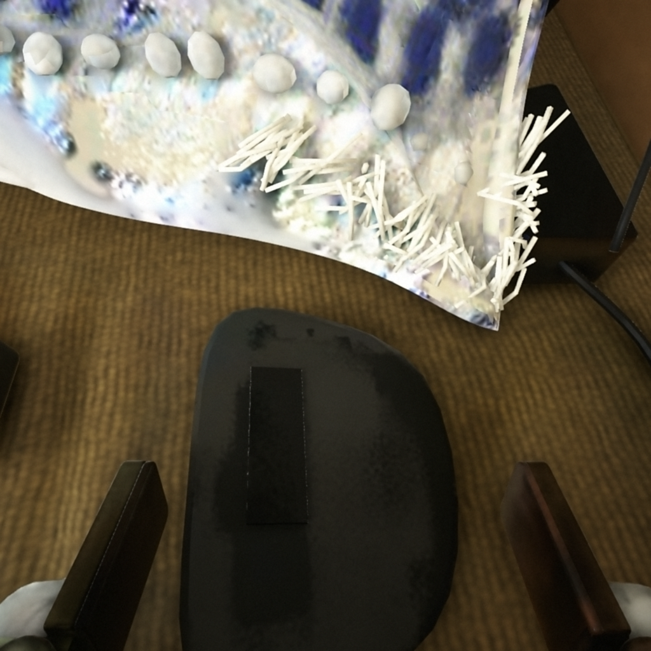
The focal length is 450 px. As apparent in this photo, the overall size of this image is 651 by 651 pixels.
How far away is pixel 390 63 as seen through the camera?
0.463 feet

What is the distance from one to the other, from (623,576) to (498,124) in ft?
0.484

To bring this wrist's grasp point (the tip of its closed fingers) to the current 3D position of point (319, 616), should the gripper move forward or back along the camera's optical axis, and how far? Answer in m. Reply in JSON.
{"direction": "back", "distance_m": 0.027}

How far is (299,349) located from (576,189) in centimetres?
12.9

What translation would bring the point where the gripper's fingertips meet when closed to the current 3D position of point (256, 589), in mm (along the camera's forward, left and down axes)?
(-25, 17, 25)

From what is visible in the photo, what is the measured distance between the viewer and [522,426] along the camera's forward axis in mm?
160

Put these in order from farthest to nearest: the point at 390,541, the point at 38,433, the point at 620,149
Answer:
the point at 620,149, the point at 38,433, the point at 390,541

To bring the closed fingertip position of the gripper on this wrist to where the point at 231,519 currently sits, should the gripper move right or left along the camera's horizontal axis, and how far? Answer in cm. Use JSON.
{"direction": "left", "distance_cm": 2.5}

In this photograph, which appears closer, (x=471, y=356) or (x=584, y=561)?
(x=584, y=561)

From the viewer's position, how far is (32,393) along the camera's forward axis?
0.166m

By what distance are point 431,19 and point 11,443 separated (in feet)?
0.647

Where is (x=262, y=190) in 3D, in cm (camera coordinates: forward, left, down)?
(14.3, 2.0, -4.3)

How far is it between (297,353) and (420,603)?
73 millimetres

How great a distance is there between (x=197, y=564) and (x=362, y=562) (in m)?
0.038

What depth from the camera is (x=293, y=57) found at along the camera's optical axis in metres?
0.128

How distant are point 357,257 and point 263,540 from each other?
96mm

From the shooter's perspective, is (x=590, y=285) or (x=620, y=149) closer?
(x=590, y=285)

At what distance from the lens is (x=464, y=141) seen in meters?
0.154

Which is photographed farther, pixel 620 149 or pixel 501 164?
pixel 620 149

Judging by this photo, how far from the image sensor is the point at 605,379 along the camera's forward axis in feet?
0.570

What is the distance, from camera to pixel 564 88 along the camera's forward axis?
0.891ft

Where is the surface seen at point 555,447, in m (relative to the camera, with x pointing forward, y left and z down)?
(0.157, -0.080, 0.042)

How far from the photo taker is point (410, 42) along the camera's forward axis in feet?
0.464

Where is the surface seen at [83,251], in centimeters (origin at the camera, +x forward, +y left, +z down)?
(19.4, 10.4, -3.2)

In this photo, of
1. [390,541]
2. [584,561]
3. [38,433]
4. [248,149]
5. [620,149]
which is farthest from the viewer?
[620,149]

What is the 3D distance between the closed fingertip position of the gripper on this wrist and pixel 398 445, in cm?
1.8

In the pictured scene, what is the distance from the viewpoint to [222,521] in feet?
0.354
